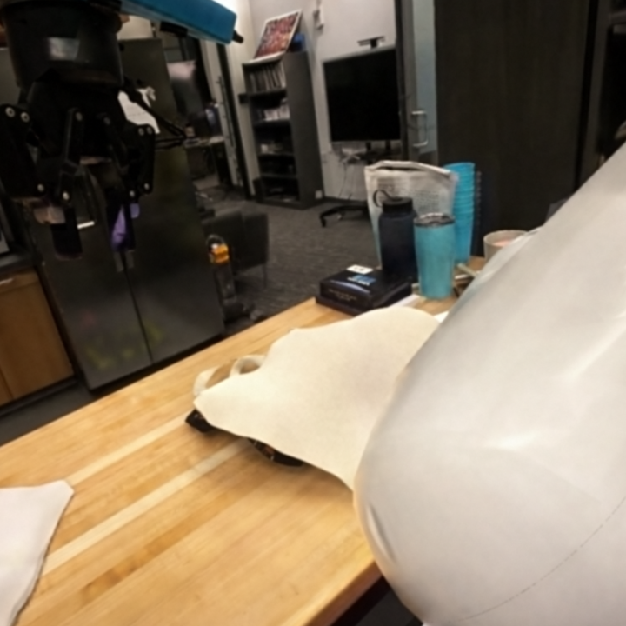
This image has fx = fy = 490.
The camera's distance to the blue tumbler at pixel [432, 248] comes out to 105.4 cm.
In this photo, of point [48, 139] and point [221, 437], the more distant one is point [221, 437].
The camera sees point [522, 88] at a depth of 134.5 cm.
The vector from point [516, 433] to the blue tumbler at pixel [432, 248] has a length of 96.1 cm.
